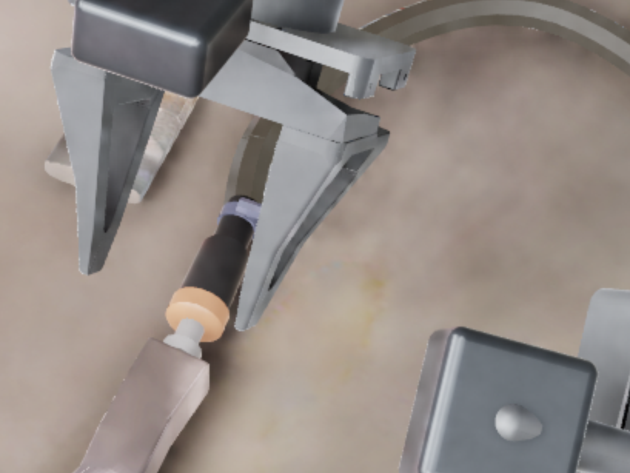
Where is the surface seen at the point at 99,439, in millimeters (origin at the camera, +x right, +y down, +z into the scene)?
(-71, 67, 909)

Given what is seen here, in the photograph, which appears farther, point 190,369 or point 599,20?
point 599,20

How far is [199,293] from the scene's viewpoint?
3.105 feet

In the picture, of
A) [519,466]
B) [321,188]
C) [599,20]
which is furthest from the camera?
[599,20]

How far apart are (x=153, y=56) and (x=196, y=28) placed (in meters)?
0.016

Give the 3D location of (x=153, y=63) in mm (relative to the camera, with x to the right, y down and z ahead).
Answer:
(-47, -50, 799)

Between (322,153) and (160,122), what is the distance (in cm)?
16.1

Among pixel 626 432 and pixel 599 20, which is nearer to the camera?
pixel 626 432

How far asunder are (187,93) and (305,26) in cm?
8.9

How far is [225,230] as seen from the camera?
0.970 metres

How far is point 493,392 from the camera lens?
0.702 meters

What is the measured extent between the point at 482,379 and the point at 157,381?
0.797ft

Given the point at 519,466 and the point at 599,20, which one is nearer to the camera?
the point at 519,466

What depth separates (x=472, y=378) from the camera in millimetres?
701

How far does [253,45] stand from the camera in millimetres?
865

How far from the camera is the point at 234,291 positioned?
3.147 ft

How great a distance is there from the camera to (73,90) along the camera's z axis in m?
0.885

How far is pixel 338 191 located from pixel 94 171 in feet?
0.266

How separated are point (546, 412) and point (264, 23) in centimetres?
21.1

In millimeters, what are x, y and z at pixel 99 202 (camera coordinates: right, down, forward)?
(-71, -11, 906)

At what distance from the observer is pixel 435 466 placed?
697 mm

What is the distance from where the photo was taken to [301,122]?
0.864 metres

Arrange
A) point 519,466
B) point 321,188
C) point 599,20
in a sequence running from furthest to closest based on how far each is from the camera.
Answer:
point 599,20 → point 321,188 → point 519,466
